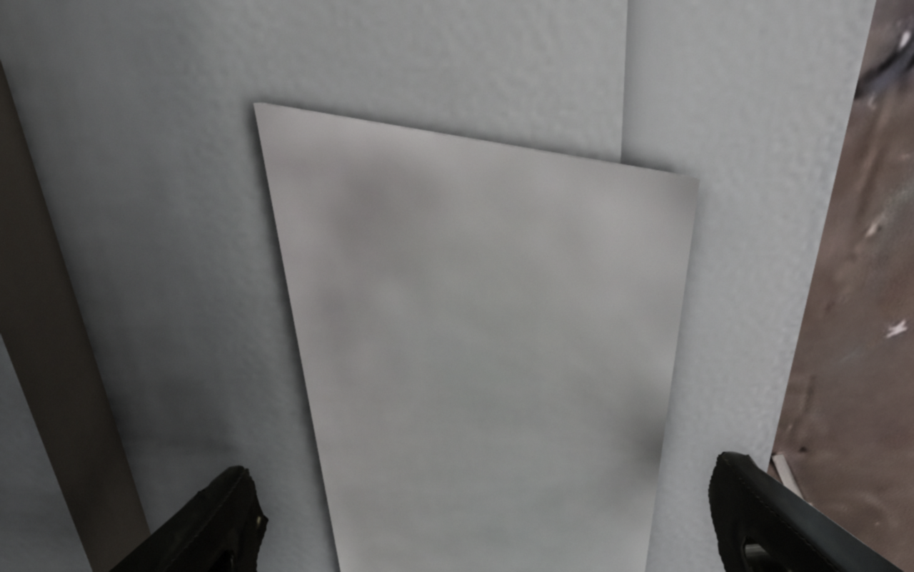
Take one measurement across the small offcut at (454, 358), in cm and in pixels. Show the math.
Real span ~ 7.5 cm
Endpoints: (297, 336), (670, 388)
Span in pixels = sqrt((670 - 297)**2 + (388 - 336)**2) = 377 px
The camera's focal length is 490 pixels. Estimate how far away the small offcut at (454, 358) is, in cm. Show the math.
Distance from the camera = focal length * real span / span in pixels = 490 * 7.5 / 377 = 9.7 cm
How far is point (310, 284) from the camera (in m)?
0.090
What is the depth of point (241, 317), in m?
0.098
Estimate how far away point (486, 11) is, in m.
0.079
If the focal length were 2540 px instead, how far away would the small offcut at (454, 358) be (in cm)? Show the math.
Distance from the camera = focal length * real span / span in pixels = 2540 * 7.5 / 377 = 50.5 cm
